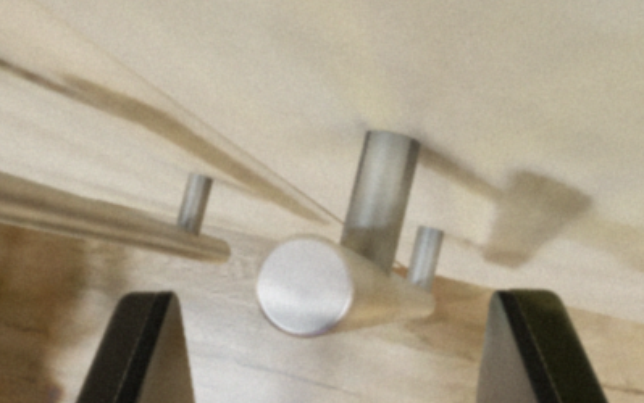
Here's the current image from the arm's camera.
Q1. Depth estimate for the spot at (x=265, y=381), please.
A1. 0.786 m

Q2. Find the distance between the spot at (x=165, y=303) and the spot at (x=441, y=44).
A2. 0.041 m

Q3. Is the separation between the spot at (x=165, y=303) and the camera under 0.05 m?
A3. no

